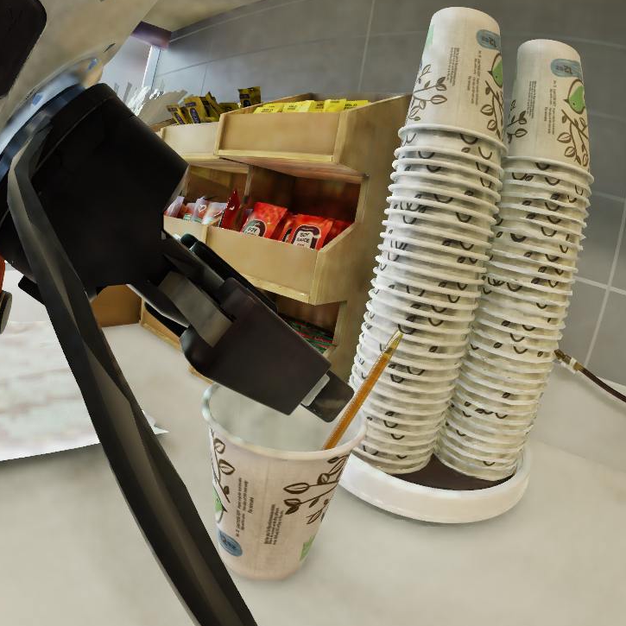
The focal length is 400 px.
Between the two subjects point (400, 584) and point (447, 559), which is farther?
point (447, 559)

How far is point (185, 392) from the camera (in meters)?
0.434

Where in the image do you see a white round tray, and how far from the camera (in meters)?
(464, 498), 0.270 meters

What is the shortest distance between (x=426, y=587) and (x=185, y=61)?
1.047 m

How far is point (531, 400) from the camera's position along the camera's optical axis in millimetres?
297

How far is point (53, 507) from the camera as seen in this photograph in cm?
22.1

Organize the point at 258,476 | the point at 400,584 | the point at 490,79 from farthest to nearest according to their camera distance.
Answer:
the point at 490,79, the point at 400,584, the point at 258,476

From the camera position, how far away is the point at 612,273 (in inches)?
15.06

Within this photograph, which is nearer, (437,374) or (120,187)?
(120,187)

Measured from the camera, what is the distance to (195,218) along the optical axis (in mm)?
528

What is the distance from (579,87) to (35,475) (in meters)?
0.528

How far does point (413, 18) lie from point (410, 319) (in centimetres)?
49.5

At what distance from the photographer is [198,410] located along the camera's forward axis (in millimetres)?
402

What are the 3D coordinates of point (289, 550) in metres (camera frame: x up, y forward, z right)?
(-0.135, 0.202, -0.013)

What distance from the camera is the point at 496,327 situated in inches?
11.45

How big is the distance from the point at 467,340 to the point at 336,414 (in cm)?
15.4

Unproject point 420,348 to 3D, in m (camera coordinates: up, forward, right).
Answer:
(-0.026, 0.286, 0.078)

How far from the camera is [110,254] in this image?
11.5 centimetres
